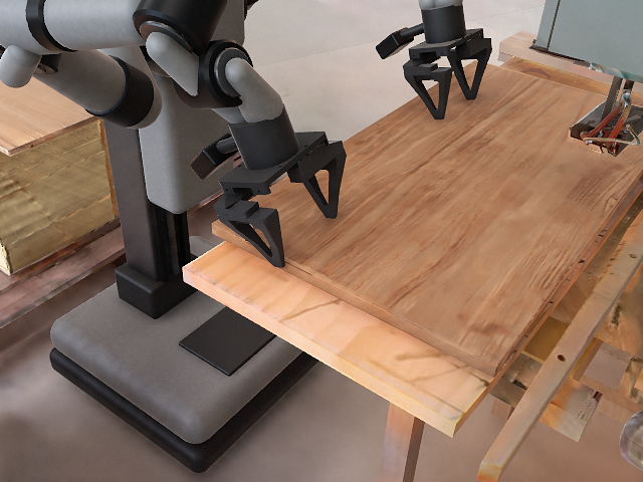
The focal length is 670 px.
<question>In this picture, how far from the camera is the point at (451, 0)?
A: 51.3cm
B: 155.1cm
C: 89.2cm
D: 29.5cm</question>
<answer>C</answer>
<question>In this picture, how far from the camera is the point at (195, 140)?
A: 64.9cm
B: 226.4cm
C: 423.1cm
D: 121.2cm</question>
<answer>D</answer>
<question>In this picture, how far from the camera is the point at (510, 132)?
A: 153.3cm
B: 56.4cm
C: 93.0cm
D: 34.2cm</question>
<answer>C</answer>
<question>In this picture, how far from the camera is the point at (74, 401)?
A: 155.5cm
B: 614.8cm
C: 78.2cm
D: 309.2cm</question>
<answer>A</answer>
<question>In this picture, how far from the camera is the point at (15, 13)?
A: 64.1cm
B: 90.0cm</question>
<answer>A</answer>
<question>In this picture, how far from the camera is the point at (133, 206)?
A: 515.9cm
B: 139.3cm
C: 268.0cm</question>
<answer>B</answer>
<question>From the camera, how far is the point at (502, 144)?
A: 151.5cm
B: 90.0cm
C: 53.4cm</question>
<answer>B</answer>
